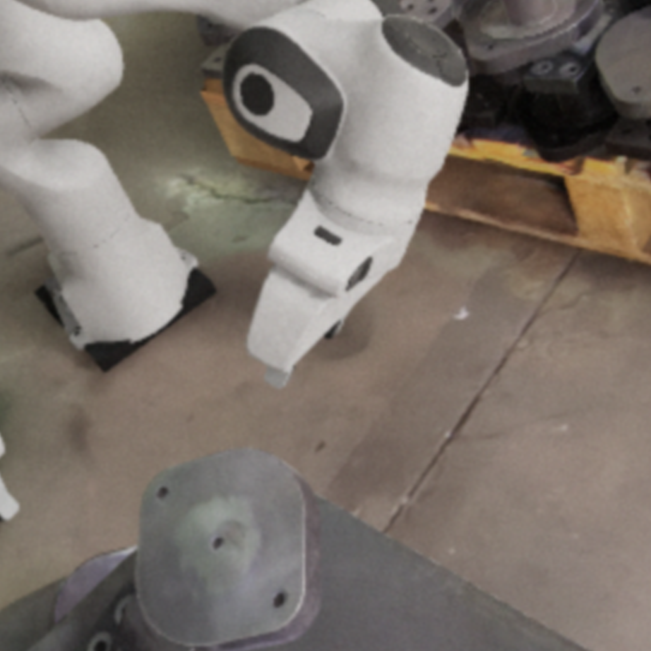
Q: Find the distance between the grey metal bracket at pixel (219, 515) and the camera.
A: 0.97 metres
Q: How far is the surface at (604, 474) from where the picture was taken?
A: 1.40 metres
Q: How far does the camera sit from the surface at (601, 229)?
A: 1.58 metres
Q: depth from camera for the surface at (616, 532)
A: 1.35 metres
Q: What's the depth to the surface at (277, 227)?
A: 1.85 metres
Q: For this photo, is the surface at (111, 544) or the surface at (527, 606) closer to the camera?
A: The surface at (527, 606)
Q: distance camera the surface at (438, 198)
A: 1.75 metres
